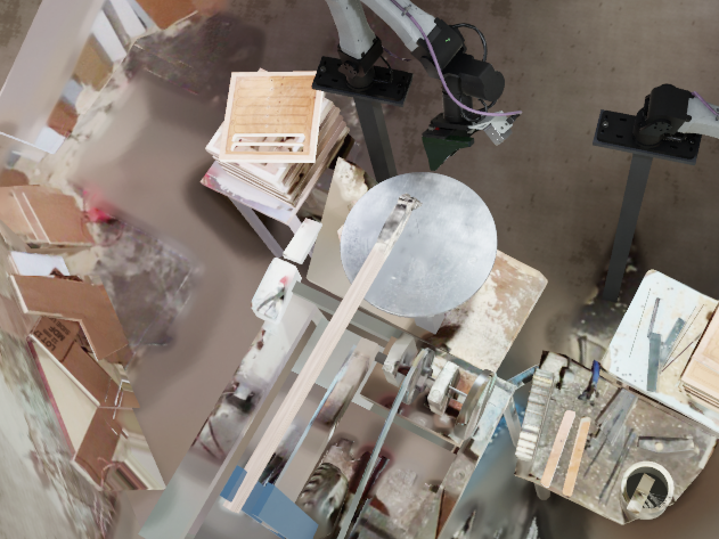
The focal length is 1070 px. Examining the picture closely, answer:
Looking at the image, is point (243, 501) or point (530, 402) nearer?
point (243, 501)

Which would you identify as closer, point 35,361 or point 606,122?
point 606,122

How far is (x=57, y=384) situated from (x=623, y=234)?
5.141 feet

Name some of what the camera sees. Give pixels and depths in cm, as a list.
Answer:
- slotted board [245,109]: 259.5 cm
- stool [684,296]: 242.4 cm

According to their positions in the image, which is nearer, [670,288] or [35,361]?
[670,288]

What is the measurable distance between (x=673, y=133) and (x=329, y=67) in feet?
2.454

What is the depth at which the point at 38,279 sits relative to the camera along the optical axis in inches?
124.87

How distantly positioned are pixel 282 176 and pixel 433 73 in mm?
657

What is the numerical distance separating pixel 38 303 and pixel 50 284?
0.097 metres

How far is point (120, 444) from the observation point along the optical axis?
9.937 feet

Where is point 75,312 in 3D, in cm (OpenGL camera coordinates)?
(-84.2, -12.9, -319.0)

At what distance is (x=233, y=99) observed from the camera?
261.2 centimetres

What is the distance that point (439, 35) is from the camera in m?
1.941

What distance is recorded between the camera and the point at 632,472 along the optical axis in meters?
2.310

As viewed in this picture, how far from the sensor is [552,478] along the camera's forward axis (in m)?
2.376

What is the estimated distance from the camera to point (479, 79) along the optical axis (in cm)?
192.6

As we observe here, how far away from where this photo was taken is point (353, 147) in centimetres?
272.1

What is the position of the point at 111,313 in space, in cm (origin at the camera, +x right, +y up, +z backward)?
(-75.9, -13.6, -328.4)
